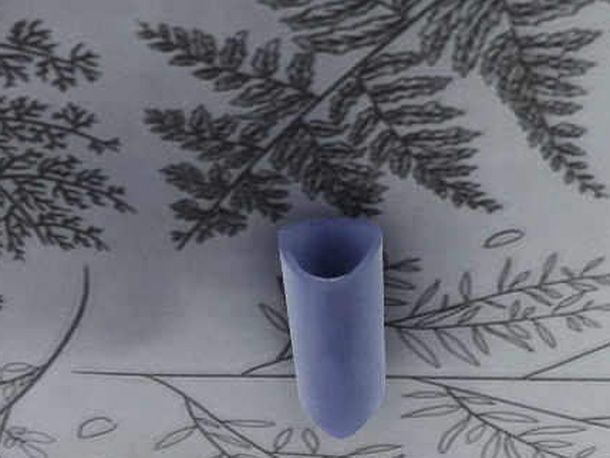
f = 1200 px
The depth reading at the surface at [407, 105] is 5.4 inches.
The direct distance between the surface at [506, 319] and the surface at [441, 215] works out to 0.9 inches.
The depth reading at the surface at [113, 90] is 5.4 inches.
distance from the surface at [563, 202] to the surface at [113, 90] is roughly 2.2 inches
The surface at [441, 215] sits 5.9 inches from the camera.
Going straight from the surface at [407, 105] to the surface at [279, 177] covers 0.7 inches.
